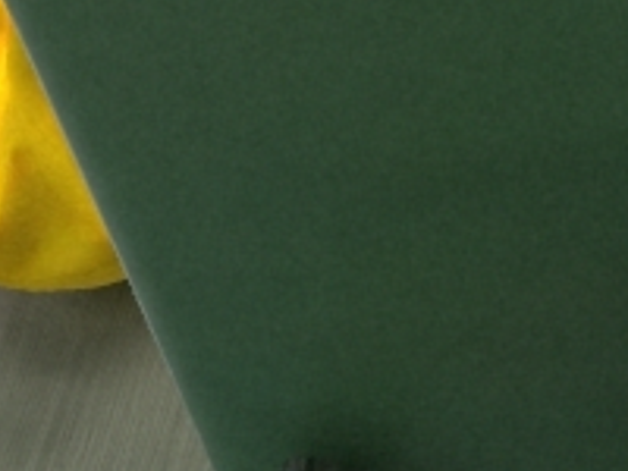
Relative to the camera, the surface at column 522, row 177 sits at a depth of 3.5 inches.
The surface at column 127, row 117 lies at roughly 3.8 inches from the camera.
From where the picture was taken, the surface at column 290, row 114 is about 3.6 inches away.
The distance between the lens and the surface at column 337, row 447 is 5.5 inches.
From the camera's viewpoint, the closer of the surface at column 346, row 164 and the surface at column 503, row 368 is the surface at column 346, row 164.
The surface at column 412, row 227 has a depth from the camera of 3.9 inches.
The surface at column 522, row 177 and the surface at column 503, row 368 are 1.2 inches apart.
